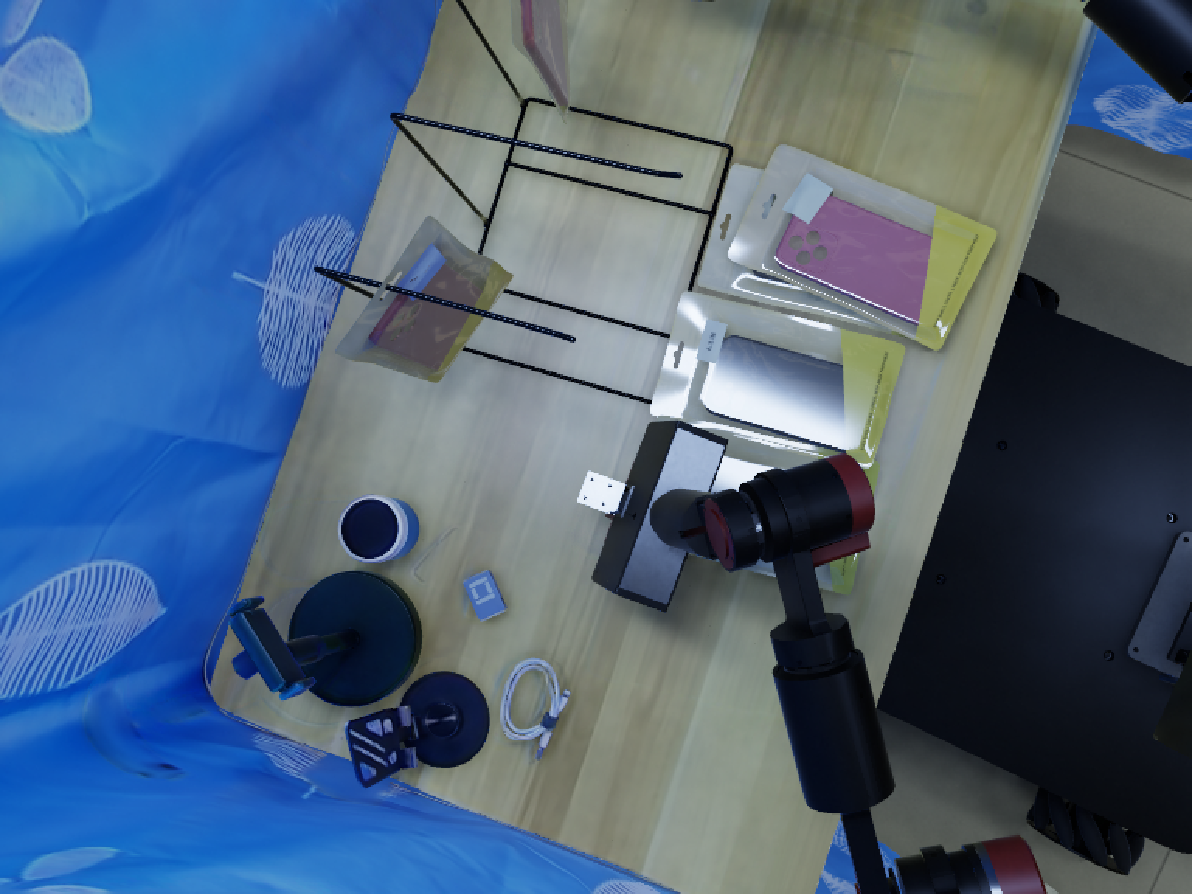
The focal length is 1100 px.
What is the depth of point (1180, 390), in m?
1.38
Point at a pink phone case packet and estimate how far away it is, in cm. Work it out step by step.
Position in the image: (840, 219)
Edges: (752, 196), (968, 291)
Span in the image = √((968 − 752)² + (291 − 196)²) = 236 px
Real span ≈ 21.2 cm
Distance from the camera = focal length × real span / span in the image = 1100 × 21.2 / 236 = 98.8 cm
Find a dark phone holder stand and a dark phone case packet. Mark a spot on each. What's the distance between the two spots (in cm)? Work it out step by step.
Dark phone holder stand: pixel (367, 649), depth ≈ 104.3 cm
Dark phone case packet: pixel (823, 387), depth ≈ 100.7 cm
Offset in the image plane ≈ 48.9 cm
Depth offset = 104.3 − 100.7 = 3.6 cm
Total distance = √(offset in the image plane² + depth offset²) = √(48.9² + 3.6²) = 49.0 cm
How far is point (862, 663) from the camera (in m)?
0.70
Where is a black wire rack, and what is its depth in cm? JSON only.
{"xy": [432, 124], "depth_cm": 79.3}
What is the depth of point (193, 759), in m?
0.94
